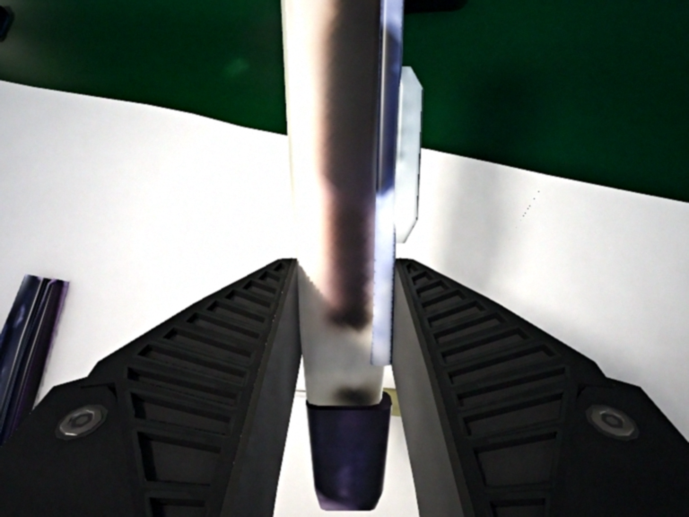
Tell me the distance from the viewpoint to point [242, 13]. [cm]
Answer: 29.1 centimetres.
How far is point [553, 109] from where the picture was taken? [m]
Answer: 0.213 metres.
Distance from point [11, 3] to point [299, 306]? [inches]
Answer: 18.8 inches.
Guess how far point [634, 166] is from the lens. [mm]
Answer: 196 millimetres.
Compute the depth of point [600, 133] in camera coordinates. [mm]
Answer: 204 millimetres.
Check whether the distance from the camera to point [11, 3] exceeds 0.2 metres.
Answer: Yes.
